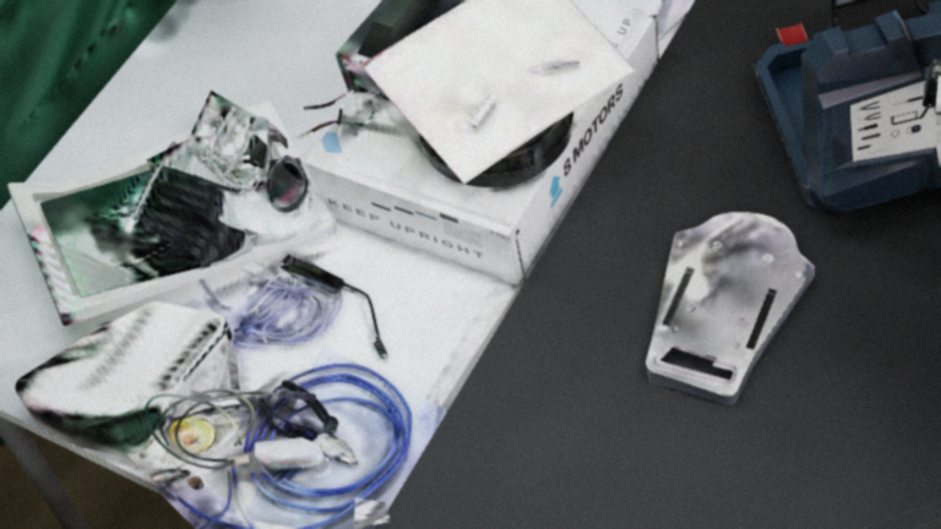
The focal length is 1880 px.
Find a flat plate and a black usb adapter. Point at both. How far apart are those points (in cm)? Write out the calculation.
Flat plate: at (727, 287), depth: about 241.5 cm
Black usb adapter: at (316, 272), depth: about 256.7 cm
Gap across the image: about 54.0 cm
Depth gap = 256.7 - 241.5 = 15.2 cm
Distance = sqrt(gap across the image^2 + depth gap^2) = sqrt(54.0^2 + 15.2^2) = 56.1 cm
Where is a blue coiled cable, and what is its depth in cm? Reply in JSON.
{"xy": [366, 490], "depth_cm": 235.8}
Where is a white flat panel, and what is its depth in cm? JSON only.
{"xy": [540, 67], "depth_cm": 249.4}
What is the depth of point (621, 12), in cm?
263.5
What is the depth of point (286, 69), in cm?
282.3
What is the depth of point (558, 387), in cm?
239.0
